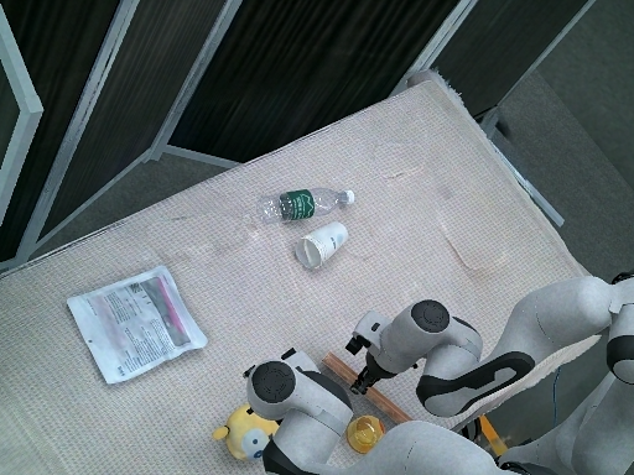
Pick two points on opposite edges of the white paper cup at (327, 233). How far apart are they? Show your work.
True size ≈ 5.7 cm
Edges: (323, 226), (337, 248)
Size in pixels = √((337 − 323)² + (248 − 226)²) = 26 px
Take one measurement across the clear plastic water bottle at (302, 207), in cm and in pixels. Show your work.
True size ≈ 6.0 cm
Edges: (299, 190), (304, 218)
Size in pixels = √((304 − 299)² + (218 − 190)²) = 28 px
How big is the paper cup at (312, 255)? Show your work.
True size ≈ 7.6 cm
Edges: (303, 236), (318, 267)
Size in pixels = √((318 − 303)² + (267 − 236)²) = 34 px
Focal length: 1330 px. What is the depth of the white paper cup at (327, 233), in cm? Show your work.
Distance = focal length × true size ÷ size in pixels = 1330 × 5.7 ÷ 26 = 291.6 cm
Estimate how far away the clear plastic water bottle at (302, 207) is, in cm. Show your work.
Distance = focal length × true size ÷ size in pixels = 1330 × 6.0 ÷ 28 = 285.0 cm
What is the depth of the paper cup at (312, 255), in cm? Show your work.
Distance = focal length × true size ÷ size in pixels = 1330 × 7.6 ÷ 34 = 297.3 cm
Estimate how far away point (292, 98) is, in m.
3.402
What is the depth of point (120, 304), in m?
2.574
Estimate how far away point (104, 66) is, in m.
2.616
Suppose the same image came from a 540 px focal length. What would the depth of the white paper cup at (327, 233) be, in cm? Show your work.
Distance = focal length × true size ÷ size in pixels = 540 × 5.7 ÷ 26 = 118.4 cm
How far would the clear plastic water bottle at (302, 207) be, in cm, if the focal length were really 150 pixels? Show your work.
Distance = focal length × true size ÷ size in pixels = 150 × 6.0 ÷ 28 = 32.1 cm
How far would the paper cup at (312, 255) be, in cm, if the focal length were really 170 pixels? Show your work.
Distance = focal length × true size ÷ size in pixels = 170 × 7.6 ÷ 34 = 38.0 cm
